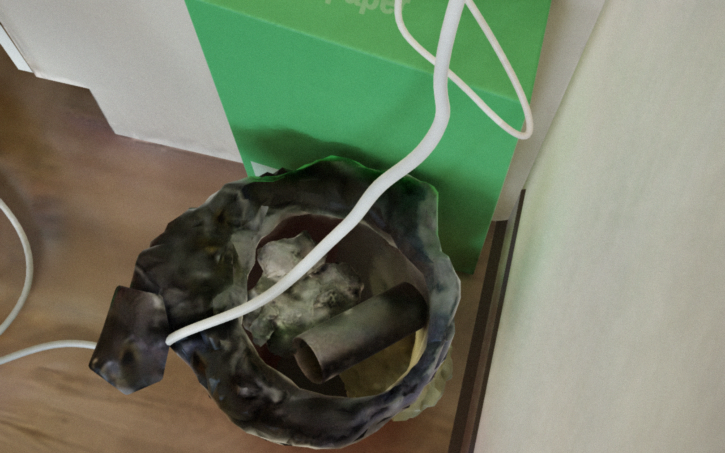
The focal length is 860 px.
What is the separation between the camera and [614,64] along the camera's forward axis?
0.501m

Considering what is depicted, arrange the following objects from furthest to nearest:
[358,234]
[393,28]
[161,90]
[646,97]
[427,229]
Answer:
[161,90]
[358,234]
[427,229]
[393,28]
[646,97]

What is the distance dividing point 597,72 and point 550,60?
0.094 meters

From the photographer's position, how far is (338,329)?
26.11 inches

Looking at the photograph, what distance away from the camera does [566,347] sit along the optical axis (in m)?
0.440

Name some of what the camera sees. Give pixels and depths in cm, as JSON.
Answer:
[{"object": "charger cable", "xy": [529, 116], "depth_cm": 43.5}]

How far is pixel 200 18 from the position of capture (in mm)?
592

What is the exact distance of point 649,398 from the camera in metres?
0.275

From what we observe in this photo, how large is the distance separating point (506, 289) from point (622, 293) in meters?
0.481

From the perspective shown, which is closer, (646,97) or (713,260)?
(713,260)

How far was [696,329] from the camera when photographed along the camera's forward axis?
24.6 centimetres

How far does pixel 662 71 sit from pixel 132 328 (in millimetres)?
430

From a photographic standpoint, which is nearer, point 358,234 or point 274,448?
point 358,234

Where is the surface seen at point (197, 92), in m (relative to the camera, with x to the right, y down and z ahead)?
(-0.162, -0.132, 0.845)

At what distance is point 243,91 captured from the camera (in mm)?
672

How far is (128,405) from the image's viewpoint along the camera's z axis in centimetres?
87.8

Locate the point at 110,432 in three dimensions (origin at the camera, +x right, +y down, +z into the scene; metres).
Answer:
(-0.256, 0.209, 0.868)

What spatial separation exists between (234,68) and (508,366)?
30.9 cm
